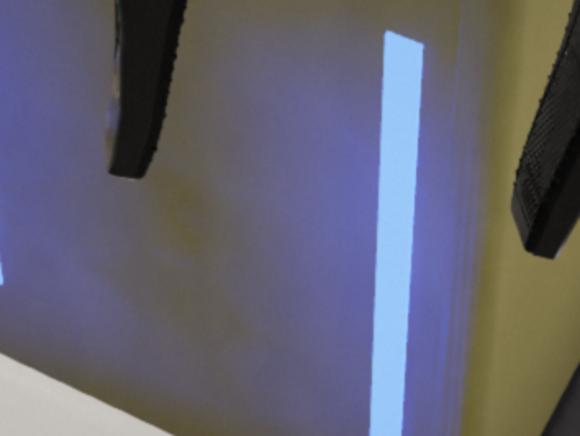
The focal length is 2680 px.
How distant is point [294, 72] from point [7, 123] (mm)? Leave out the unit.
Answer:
185
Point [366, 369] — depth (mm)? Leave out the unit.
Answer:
1207
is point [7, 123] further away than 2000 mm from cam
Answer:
no
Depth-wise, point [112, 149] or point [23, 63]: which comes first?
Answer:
point [112, 149]
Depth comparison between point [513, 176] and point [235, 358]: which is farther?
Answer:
point [235, 358]
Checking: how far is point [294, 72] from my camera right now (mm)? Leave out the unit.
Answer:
1060
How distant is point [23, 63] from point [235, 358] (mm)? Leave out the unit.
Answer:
192
